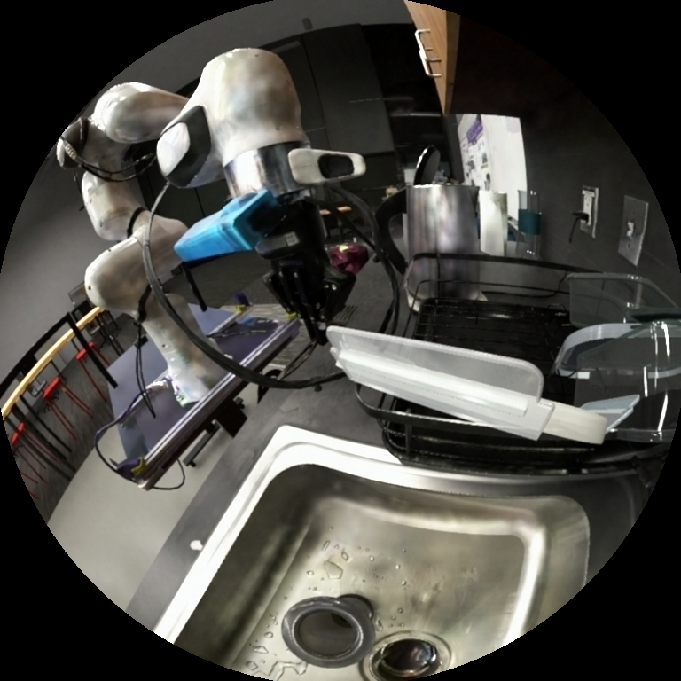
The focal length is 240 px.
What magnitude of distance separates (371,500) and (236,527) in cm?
19.0

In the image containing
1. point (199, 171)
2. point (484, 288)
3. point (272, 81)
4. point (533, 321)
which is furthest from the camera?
point (484, 288)

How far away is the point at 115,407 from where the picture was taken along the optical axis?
0.543 m

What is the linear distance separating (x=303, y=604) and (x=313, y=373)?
31.3 cm

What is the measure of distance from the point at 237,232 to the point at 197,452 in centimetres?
153.2

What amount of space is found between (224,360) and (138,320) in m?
0.367

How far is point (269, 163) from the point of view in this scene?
5.95 inches

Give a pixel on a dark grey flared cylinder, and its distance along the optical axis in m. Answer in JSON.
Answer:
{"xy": [340, 608], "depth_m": 0.110}

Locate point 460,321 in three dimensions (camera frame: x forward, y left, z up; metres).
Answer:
(0.345, -0.190, 0.030)

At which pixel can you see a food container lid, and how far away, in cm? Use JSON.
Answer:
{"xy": [483, 395], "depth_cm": 4.5}

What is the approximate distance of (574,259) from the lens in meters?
0.365

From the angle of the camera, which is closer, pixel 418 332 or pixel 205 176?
pixel 205 176

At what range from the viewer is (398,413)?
0.132 m

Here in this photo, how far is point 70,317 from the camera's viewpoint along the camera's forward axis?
1.473 feet

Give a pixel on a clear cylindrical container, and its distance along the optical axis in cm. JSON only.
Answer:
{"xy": [528, 236], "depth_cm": 52.7}

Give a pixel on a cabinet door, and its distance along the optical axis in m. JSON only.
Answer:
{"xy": [447, 97], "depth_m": 0.357}

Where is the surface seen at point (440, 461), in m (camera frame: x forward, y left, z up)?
(0.169, -0.083, -0.101)

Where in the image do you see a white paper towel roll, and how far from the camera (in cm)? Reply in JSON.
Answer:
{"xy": [492, 221], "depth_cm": 55.2}

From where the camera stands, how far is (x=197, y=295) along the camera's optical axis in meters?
0.920

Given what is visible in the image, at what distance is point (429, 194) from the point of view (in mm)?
315

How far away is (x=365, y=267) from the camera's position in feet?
2.306

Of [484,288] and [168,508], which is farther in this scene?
[168,508]
